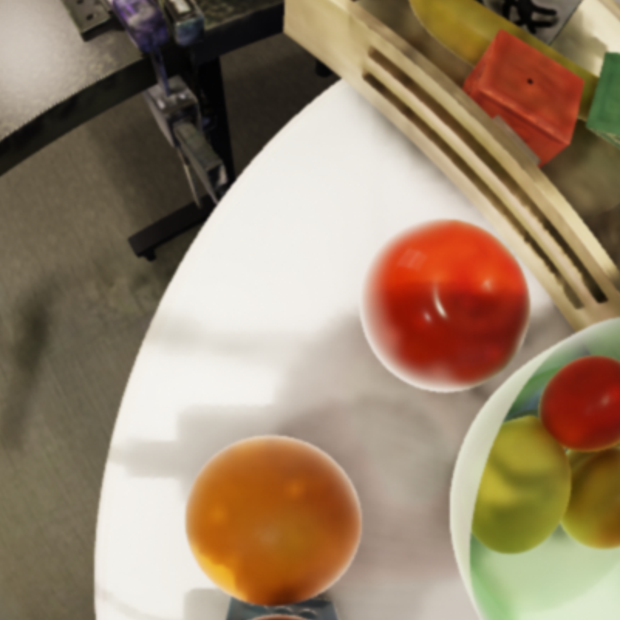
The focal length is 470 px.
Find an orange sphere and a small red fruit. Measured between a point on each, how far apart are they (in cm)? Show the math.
Orange sphere: at (269, 548), depth ~ 15.0 cm
Small red fruit: at (594, 422), depth ~ 15.9 cm
Gap across the image ~ 13.8 cm
Depth gap = 15.9 - 15.0 = 0.9 cm
Distance = sqrt(gap across the image**2 + depth gap**2) = sqrt(13.8**2 + 0.9**2) = 13.8 cm
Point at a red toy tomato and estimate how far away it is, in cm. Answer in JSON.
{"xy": [453, 303], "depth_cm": 15.6}
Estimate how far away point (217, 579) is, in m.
0.162
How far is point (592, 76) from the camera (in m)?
0.196
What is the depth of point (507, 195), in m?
0.199
